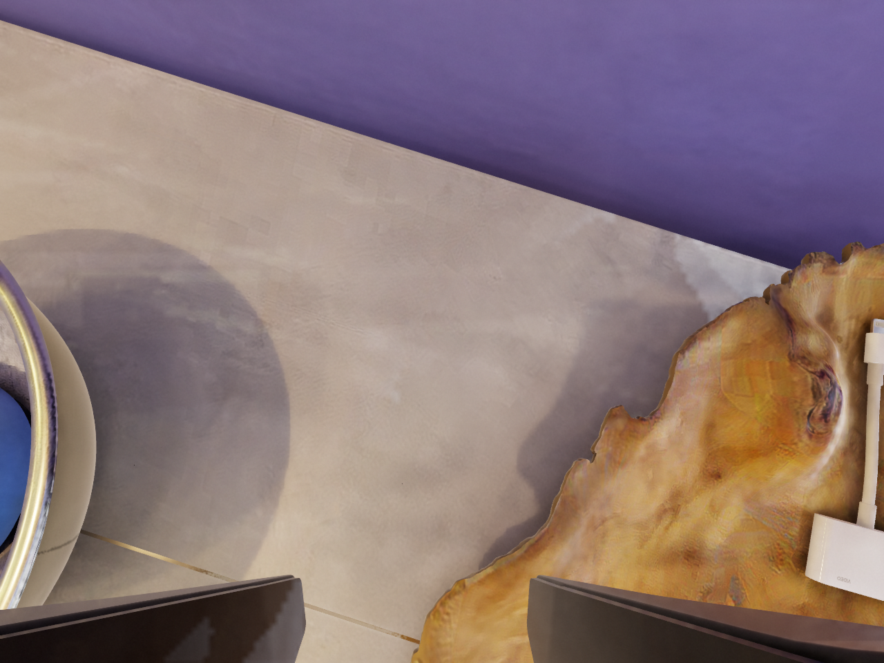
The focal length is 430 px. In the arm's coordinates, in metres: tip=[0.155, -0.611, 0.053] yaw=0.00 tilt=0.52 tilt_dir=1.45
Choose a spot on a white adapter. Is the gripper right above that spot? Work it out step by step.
White adapter: at (833, 554)
Going straight down, the gripper lands at: (414, 504)
Offset right in the picture ≈ 0.172 m
Offset up in the picture ≈ -0.018 m
Picture right, in the arm's axes = (cos(yaw), sin(yaw)) = (cos(0.00), sin(0.00)) = (1.000, 0.000)
Picture up, in the arm's axes = (-sin(yaw), cos(yaw)) = (0.000, 1.000)
Move = offset right · picture right + offset up · picture up = 0.172 · (1.000, 0.000) + (-0.018) · (0.000, 1.000) = (0.172, -0.018) m
New position = tip + move = (0.155, -0.611) + (0.172, -0.018) = (0.327, -0.629) m
Distance to move = √(0.172² + (-0.018)²) = 0.173 m
Lined up (within 0.02 m)? 0.173 ≥ 0.02, so no
